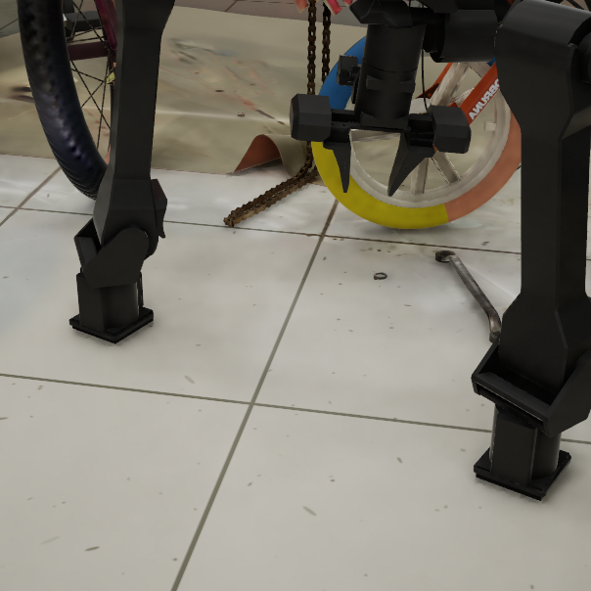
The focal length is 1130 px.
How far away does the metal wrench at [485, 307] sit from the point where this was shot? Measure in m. Roughly 1.20 m.
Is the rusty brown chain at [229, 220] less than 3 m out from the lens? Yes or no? Yes.
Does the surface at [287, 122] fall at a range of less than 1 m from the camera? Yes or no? No.
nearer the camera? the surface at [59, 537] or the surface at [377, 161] Going with the surface at [59, 537].
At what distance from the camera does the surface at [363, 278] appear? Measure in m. 1.30 m, roughly.
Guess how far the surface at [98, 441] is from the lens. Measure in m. 1.01 m.
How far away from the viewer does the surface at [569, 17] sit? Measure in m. Maybe 0.76 m.
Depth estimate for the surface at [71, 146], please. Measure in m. About 1.31 m.
